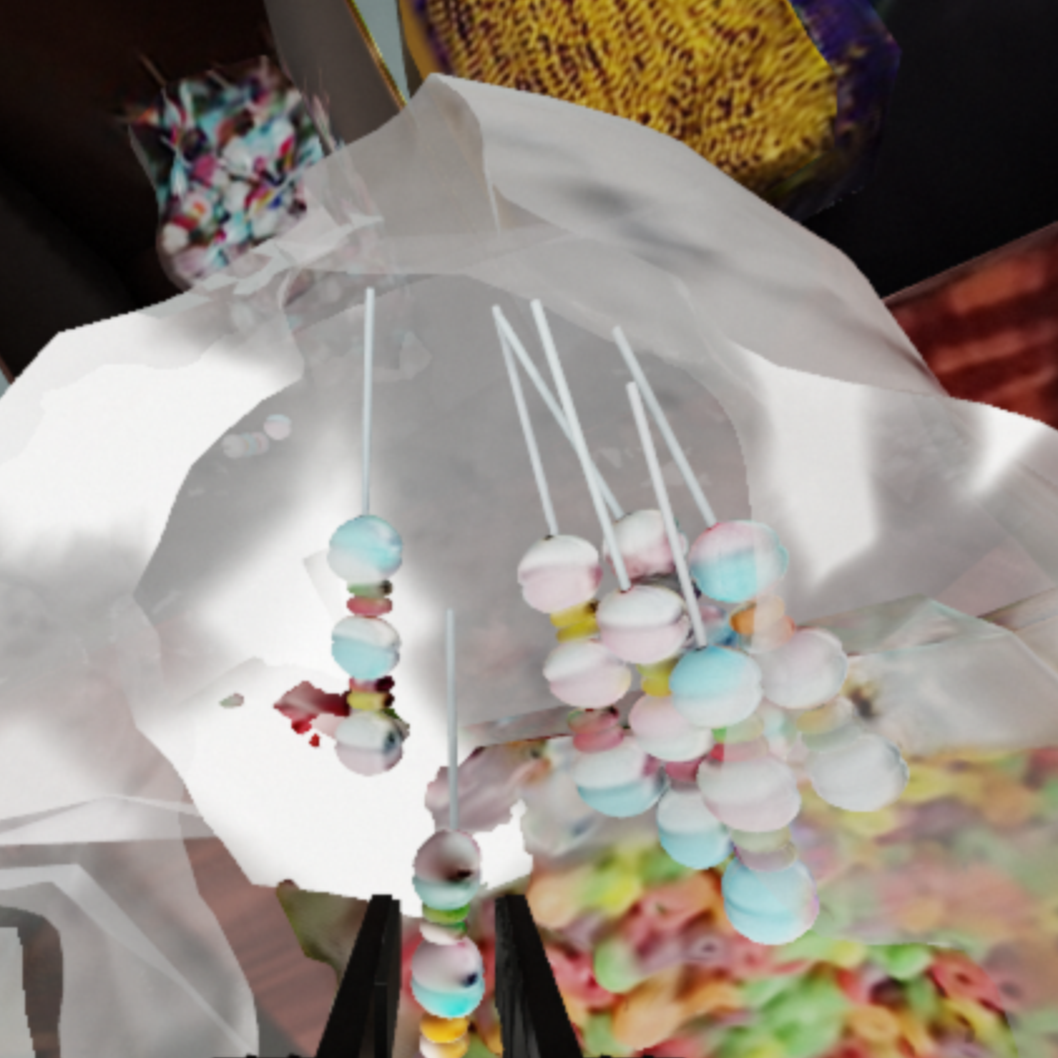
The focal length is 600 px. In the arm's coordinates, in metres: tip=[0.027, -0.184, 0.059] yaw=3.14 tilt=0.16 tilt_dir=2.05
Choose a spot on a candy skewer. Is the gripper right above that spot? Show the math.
Candy skewer: at (456, 988)
Going straight down, the gripper lands at: (442, 894)
Error right in the image ~ 0.005 m
Error up in the image ~ -0.031 m
Image right, in the arm's axes = (cos(yaw), sin(yaw)) = (cos(3.14), sin(3.14)) = (-1.000, 0.002)
Image up, in the arm's axes = (-sin(yaw), cos(yaw)) = (-0.002, -1.000)
Move = error right * image right + error up * image up = 0.005 * (-1.000, 0.002) + (-0.031) * (-0.002, -1.000) = (-0.005, 0.031) m
Target = tip + move = (0.027, -0.184) + (-0.005, 0.031) = (0.022, -0.153) m
Distance to move = sqrt((-0.005)**2 + 0.031**2) = 0.031 m
Lined up (within 0.02 m)? 0.031 >= 0.02, so no
